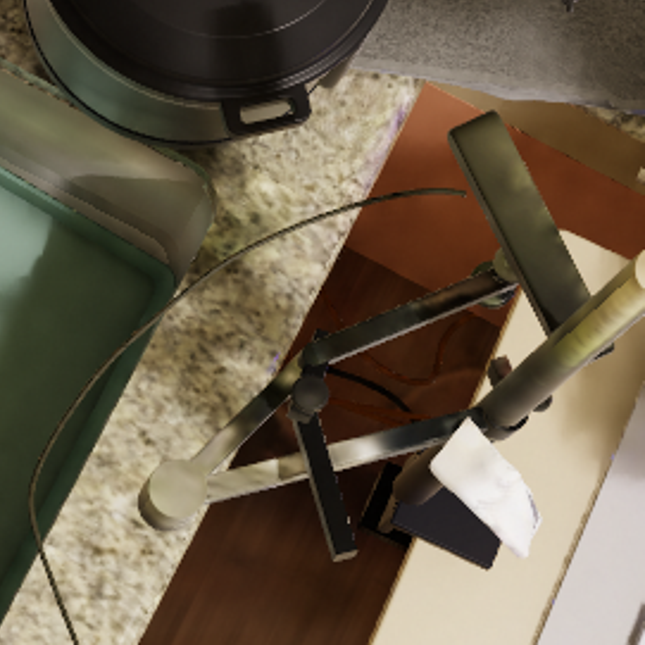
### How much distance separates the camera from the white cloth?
The white cloth sits 7.8 feet from the camera.

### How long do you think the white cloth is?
The real-world length of the white cloth comes to approximately 0.3 feet.

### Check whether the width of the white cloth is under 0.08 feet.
No

